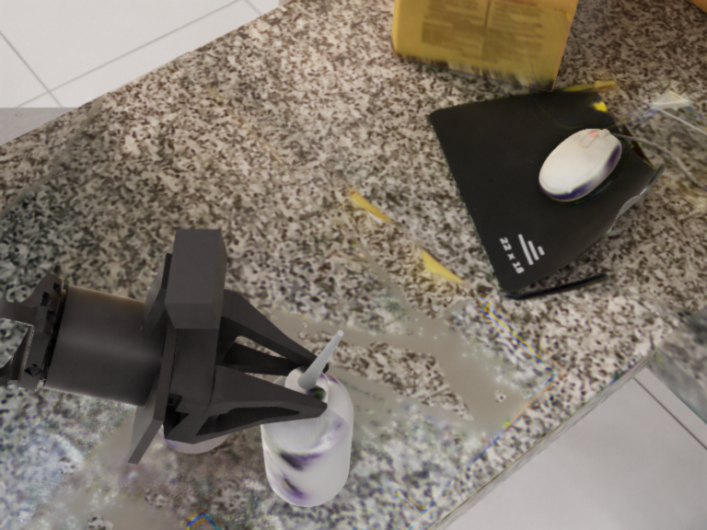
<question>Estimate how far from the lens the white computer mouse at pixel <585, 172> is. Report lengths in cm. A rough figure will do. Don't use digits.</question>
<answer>eighty-seven centimetres</answer>
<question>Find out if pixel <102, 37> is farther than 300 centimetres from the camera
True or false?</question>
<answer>false</answer>
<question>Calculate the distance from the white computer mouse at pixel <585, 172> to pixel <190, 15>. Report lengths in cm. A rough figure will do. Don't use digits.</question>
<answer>one hundred thirty-four centimetres</answer>
